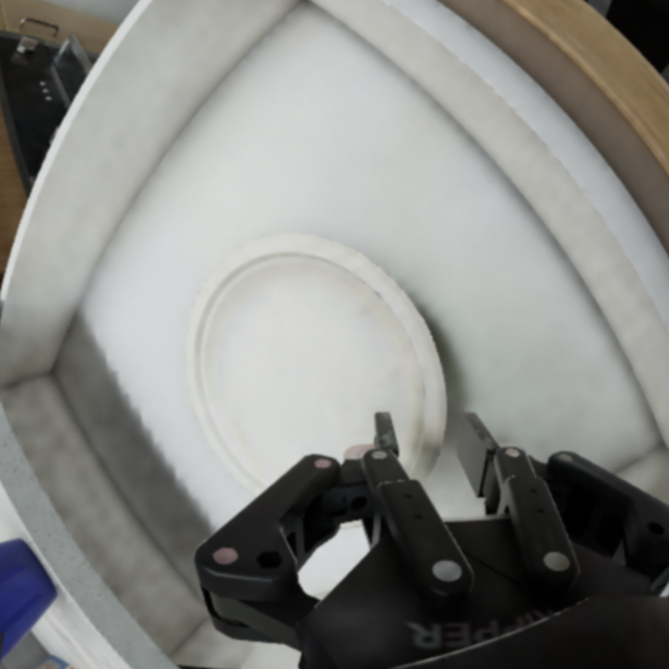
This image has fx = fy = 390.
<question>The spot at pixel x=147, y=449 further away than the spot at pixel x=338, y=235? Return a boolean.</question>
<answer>True</answer>
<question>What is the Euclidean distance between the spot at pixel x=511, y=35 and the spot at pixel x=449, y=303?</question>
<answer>14.5 cm</answer>
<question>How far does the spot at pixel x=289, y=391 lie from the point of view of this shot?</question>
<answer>23.6 cm</answer>
